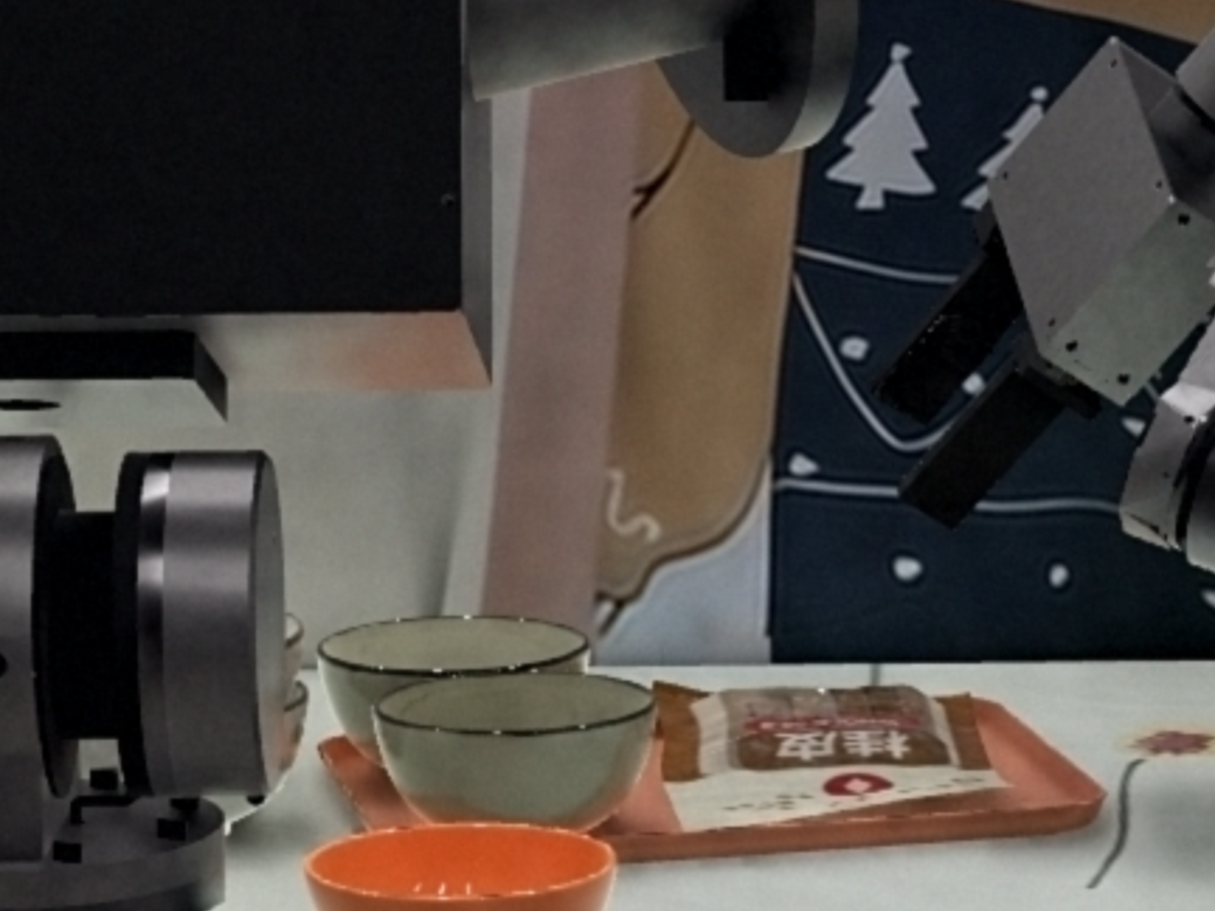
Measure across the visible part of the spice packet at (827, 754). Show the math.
True size ≈ 13.7 cm
Opposite edges: (660, 754), (986, 754)
Size in the image = 986 - 660 = 326 px
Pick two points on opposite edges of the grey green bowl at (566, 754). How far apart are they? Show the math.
True size ≈ 10.9 cm
Opposite edges: (377, 740), (649, 756)
Size in the image = √((649 - 377)² + (756 - 740)²) = 272 px
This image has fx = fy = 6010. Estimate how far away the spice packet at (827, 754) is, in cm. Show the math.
Distance from the camera = focal length · true size / size in the image = 6010 · 13.7 / 326 = 252.6 cm
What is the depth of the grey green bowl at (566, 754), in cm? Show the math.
Distance from the camera = focal length · true size / size in the image = 6010 · 10.9 / 272 = 240.8 cm
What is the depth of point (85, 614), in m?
1.834
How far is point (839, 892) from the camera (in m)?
2.346
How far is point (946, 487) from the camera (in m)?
2.412
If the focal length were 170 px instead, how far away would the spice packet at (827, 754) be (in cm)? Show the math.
Distance from the camera = focal length · true size / size in the image = 170 · 13.7 / 326 = 7.1 cm
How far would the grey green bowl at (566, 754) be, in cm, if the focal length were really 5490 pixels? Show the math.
Distance from the camera = focal length · true size / size in the image = 5490 · 10.9 / 272 = 220.0 cm
